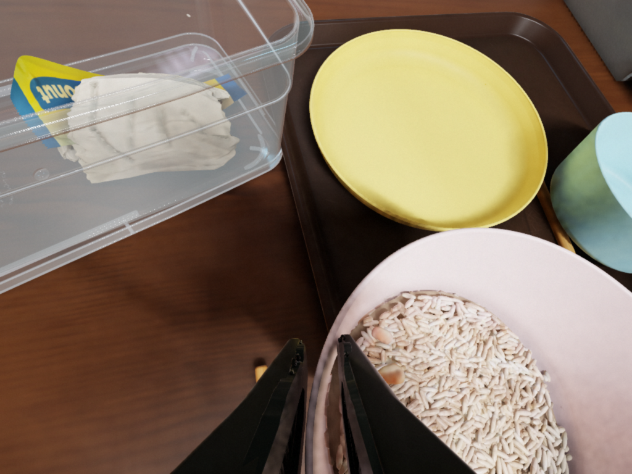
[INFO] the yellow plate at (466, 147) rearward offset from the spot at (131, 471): 93 millimetres
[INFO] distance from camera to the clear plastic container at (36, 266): 172 millimetres
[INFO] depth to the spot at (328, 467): 96 millimetres
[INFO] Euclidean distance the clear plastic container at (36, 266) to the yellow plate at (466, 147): 304 millimetres
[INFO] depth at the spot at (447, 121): 256 millimetres
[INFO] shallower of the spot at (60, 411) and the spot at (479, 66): the spot at (60, 411)
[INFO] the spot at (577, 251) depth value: 232 millimetres
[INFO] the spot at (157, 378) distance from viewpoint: 171 millimetres
